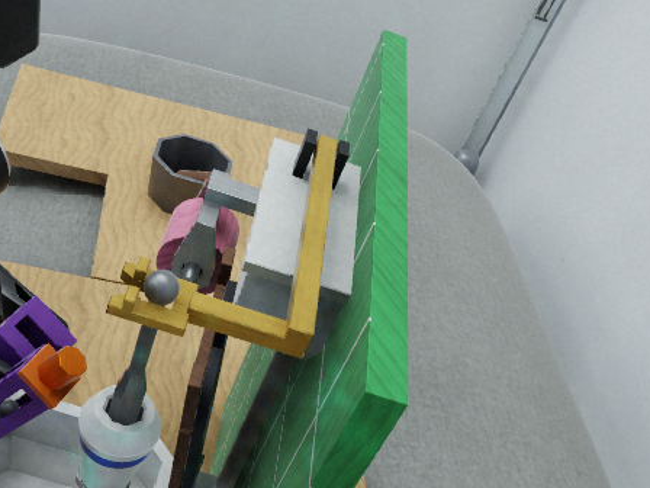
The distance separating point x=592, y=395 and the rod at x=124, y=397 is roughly 71.8 centimetres.
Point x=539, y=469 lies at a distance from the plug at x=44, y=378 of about 39.3 centimetres.
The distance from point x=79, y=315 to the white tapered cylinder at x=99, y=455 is 28.3 centimetres.
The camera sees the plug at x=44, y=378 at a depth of 26.0 centimetres.
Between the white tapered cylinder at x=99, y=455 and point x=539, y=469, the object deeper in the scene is point x=539, y=469.
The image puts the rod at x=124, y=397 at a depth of 20.6 centimetres.
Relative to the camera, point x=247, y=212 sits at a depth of 35.2 centimetres.
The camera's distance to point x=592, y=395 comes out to 84.2 centimetres.
